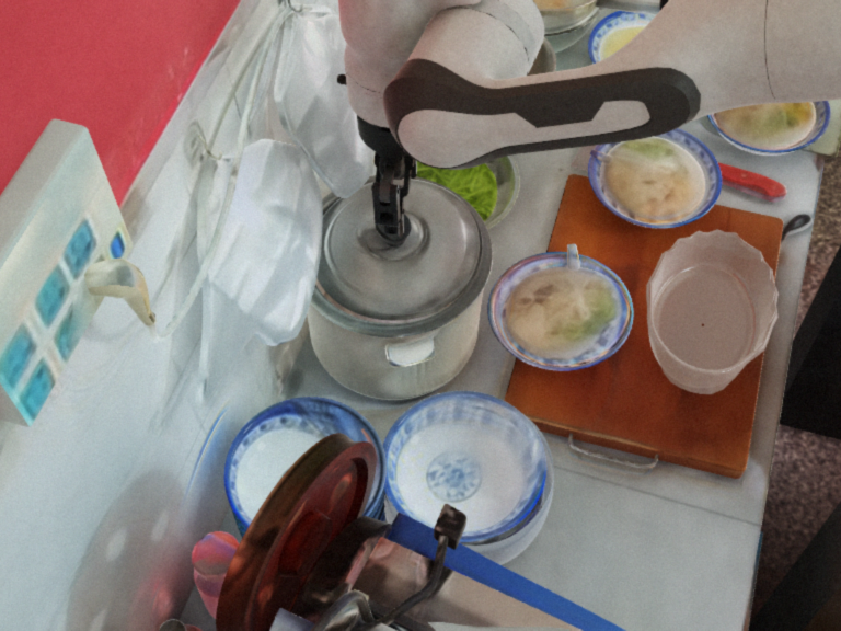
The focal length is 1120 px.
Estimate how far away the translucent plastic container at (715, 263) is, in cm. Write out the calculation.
Real size ≈ 16.0 cm
Opposite edges: (647, 314), (777, 308)
Size in pixels = √((777 − 647)² + (314 − 308)²) = 130 px
Distance = focal length × real size ÷ size in pixels = 1120 × 16.0 ÷ 130 = 137.8 cm
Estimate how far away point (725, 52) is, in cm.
81.6
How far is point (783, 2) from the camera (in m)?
0.79
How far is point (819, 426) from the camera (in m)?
2.22
